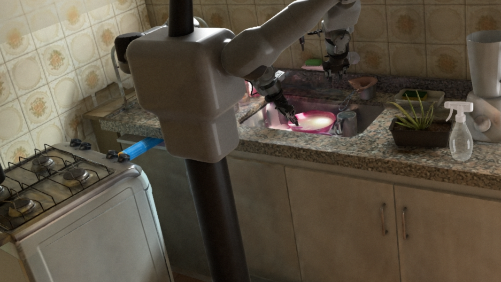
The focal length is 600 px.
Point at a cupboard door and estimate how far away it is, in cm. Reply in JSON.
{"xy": [442, 257], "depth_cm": 200.7}
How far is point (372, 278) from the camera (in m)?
2.210
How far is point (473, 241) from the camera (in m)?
1.919
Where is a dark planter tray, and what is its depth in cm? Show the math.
Location: (408, 127)
Opposite edges: (396, 117), (453, 119)
Size in the image = sqrt((453 - 396)^2 + (119 - 117)^2) = 57 px
True size ≈ 18.6 cm
Distance = focal length * true size / size in the image = 600 * 18.6 / 57 = 195.8 cm
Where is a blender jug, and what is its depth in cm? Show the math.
Location: (487, 49)
Opposite edges: (490, 30), (498, 96)
Size in the image = sqrt((498 - 490)^2 + (96 - 30)^2) = 66 px
True size ≈ 21.6 cm
Distance = focal length * true size / size in the image = 600 * 21.6 / 66 = 196.4 cm
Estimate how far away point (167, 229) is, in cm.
273.7
